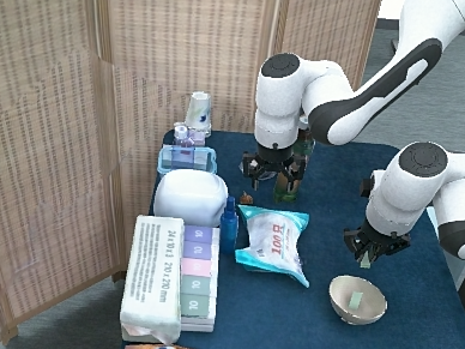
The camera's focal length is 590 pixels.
<question>What's the minimum gripper opening that fits around the long white tissue pack at 157,289, in centimetres? Number only.</question>
<answer>10.7</answer>
